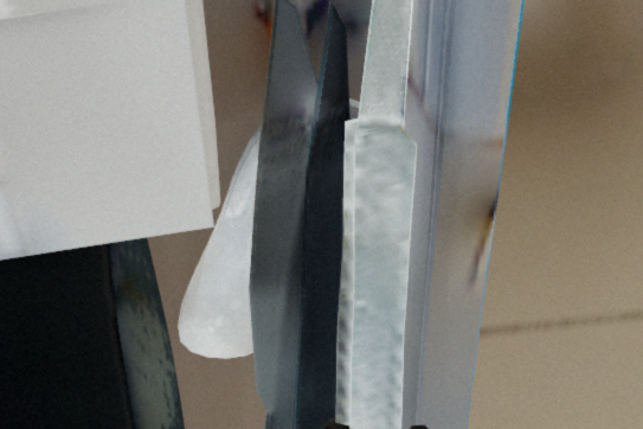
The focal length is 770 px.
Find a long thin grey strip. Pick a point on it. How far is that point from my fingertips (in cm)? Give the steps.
Where the fingertips would meet: pixel (374, 419), depth ≈ 14.0 cm
Long thin grey strip: pixel (383, 166), depth ≈ 10.9 cm
Forward = object depth - fingertip depth = 10.9 - 14.0 = -3.1 cm
Right of the fingertips ≈ 0.0 cm
Down from the fingertips ≈ -4.1 cm
Total distance = √(forward² + right² + down²) = √((-3.1)² + 0.0² + (-4.1)²) = 5.1 cm
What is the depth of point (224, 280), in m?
0.162
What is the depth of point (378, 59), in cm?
10.1
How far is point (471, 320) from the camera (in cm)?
13.8
